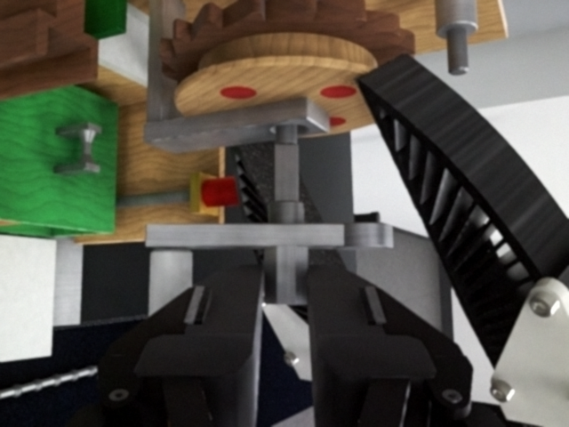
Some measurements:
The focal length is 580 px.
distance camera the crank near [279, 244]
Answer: 204 millimeters
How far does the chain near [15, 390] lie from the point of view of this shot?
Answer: 366 millimeters
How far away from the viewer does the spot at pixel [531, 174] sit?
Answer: 182 millimeters
